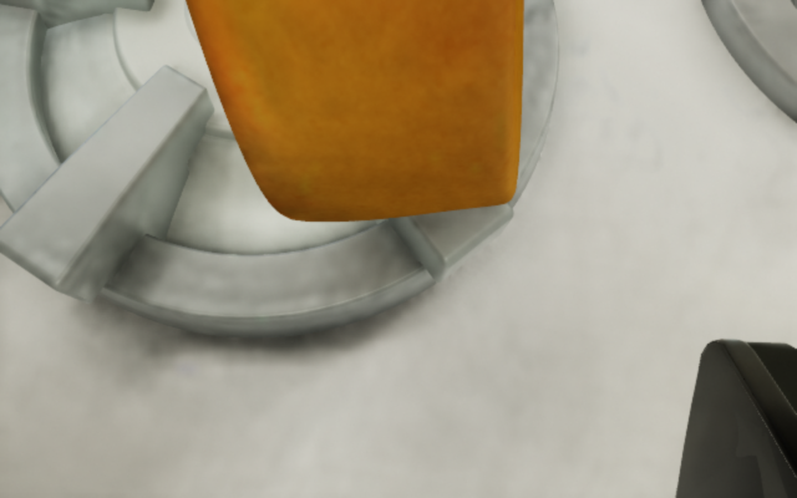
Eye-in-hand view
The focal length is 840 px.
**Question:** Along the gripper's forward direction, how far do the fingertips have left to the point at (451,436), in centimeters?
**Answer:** 6.9 cm

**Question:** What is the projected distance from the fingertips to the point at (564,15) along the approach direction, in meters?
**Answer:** 0.142 m

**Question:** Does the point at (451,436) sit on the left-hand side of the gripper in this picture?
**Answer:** no

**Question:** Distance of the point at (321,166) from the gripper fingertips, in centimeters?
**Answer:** 3.3 cm

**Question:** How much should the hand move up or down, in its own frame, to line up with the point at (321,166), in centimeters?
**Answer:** 1.1 cm up

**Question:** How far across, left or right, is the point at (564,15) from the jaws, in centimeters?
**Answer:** 4.8 cm to the right

